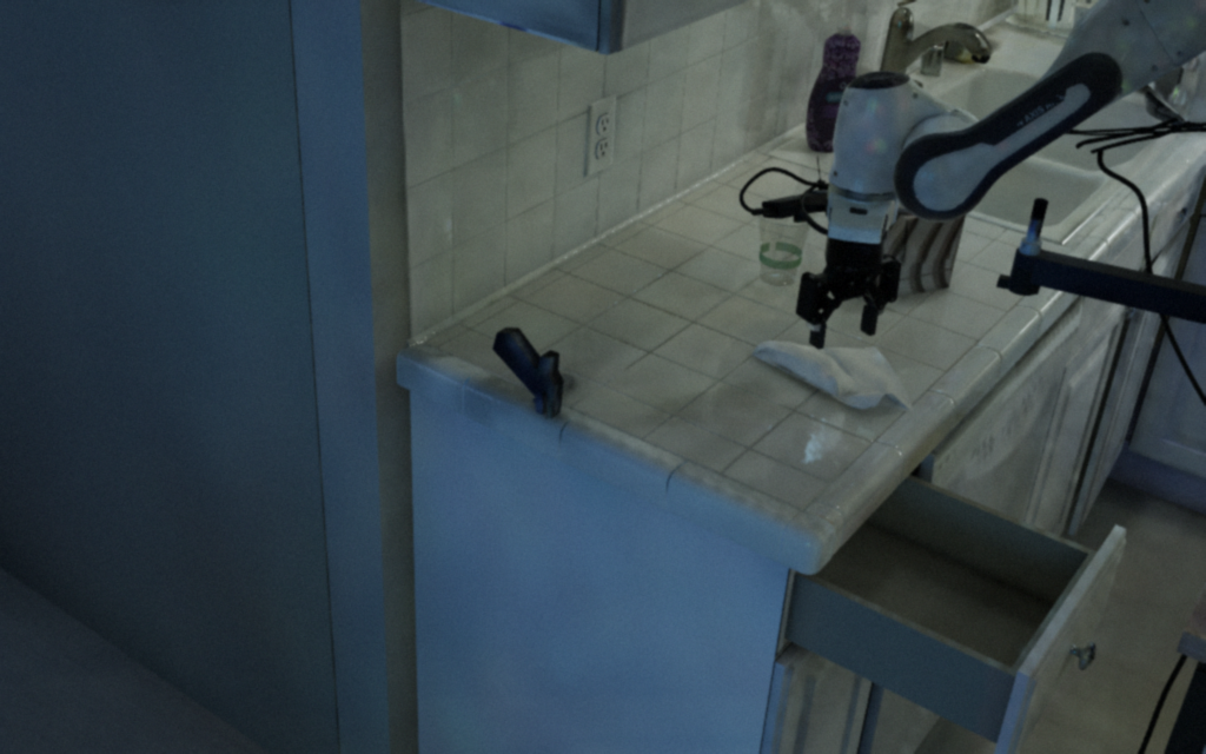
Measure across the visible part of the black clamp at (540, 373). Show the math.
True size ≈ 11.3 cm
Endpoints: (509, 327), (561, 403)
Size in the image = √((561 - 509)² + (403 - 327)²) = 92 px
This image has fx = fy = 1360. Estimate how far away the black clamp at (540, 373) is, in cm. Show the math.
Distance from the camera = focal length × true size / size in the image = 1360 × 11.3 / 92 = 167.0 cm
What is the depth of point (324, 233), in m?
1.731
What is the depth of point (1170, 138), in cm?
265.1
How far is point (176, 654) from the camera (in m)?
2.457
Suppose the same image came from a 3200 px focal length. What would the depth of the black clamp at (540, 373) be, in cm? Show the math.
Distance from the camera = focal length × true size / size in the image = 3200 × 11.3 / 92 = 393.0 cm
